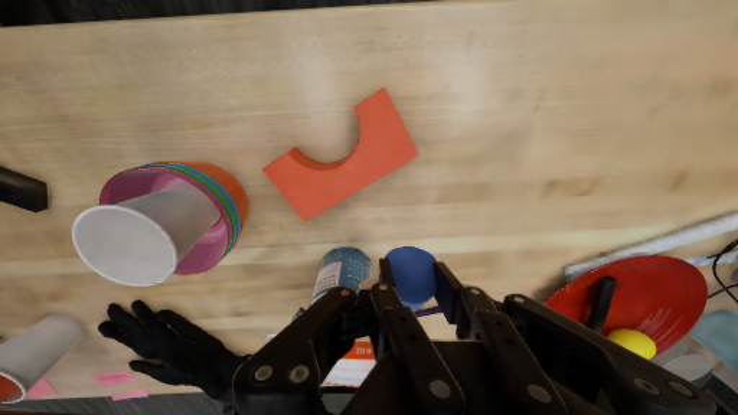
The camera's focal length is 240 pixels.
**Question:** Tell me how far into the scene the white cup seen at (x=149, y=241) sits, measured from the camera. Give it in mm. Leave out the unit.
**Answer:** 244

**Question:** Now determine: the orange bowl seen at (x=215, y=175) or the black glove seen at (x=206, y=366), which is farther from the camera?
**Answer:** black glove

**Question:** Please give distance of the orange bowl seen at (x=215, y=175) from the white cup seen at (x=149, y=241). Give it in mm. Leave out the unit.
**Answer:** 94

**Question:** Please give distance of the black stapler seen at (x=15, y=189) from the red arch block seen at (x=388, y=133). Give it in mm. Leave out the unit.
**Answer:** 443

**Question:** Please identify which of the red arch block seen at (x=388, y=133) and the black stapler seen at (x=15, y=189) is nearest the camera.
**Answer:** red arch block

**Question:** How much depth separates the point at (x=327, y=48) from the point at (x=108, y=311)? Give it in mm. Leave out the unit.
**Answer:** 129

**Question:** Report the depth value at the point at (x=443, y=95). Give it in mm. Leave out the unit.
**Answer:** 258

